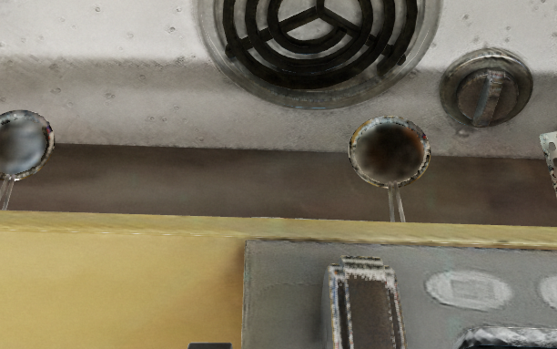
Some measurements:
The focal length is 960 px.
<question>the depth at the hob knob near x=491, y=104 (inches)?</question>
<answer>Its depth is about 21.5 in.</answer>
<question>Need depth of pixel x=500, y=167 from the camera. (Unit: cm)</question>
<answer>It's 59.1 cm away.</answer>
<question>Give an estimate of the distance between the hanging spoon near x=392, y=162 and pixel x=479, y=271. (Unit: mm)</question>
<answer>Around 201 mm.</answer>
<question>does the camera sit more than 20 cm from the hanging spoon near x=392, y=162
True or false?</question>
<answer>true</answer>
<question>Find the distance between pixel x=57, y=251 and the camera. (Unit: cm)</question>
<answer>Close to 30.6 cm.</answer>
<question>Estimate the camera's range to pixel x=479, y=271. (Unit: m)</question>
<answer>It's 0.298 m away.</answer>
